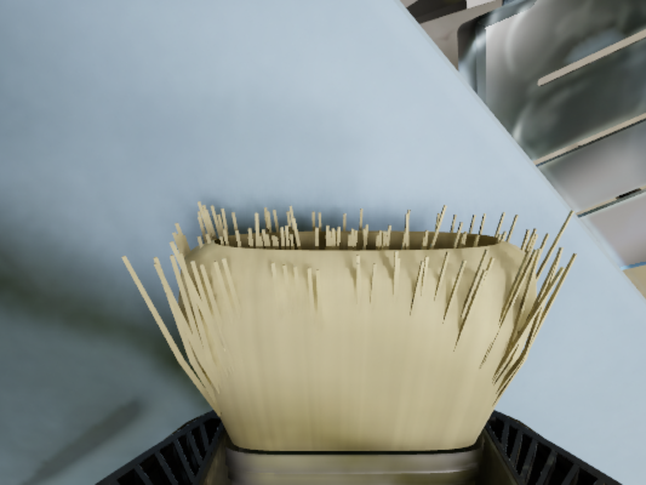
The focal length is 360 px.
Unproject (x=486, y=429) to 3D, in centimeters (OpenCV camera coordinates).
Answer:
(3.3, 3.8, 7.2)

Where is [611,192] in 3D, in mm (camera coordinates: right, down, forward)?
(284, -49, 345)

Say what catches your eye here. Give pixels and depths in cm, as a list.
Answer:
- paint brush [349,361]: 5.5 cm

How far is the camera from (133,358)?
11.5 cm

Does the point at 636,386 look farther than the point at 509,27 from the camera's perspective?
No

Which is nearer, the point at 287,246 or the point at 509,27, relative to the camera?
the point at 287,246

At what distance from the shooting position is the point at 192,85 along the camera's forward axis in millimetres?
83

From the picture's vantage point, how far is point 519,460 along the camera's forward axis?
0.223 ft

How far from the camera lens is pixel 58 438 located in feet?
0.428

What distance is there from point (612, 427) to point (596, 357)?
34 mm

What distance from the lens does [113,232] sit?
0.098m

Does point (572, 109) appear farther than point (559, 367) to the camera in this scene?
Yes

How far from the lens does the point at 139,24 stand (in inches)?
3.11

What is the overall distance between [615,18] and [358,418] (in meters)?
0.386

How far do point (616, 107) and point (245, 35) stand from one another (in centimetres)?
37.2

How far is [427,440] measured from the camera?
6.8 centimetres

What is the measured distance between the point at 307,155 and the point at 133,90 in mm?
42

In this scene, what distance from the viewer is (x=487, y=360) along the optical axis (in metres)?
0.056
